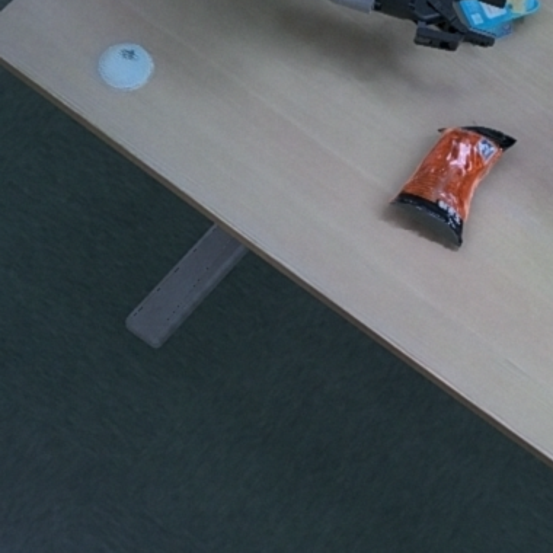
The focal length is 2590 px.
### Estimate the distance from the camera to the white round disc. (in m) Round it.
3.6 m

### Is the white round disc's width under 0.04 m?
nope

